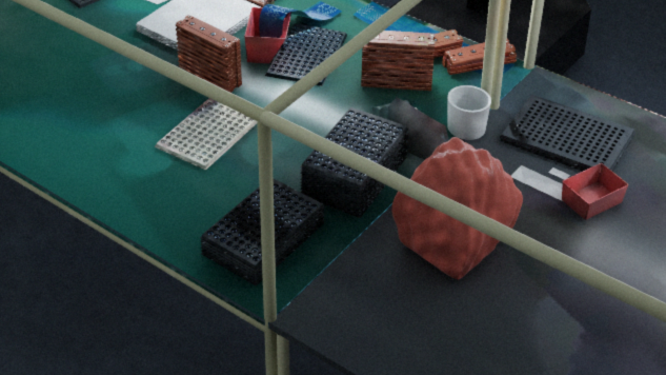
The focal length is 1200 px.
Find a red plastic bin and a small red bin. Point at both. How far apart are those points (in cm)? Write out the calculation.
Red plastic bin: at (258, 55), depth: about 342.2 cm
Small red bin: at (602, 194), depth: about 295.8 cm
Gap in the image plane: about 91.8 cm
Depth gap = 342.2 - 295.8 = 46.4 cm
Straight-line distance = sqrt(gap in the image plane^2 + depth gap^2) = sqrt(91.8^2 + 46.4^2) = 102.9 cm
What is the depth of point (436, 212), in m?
2.682
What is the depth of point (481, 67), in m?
3.379
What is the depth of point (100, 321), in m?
3.662
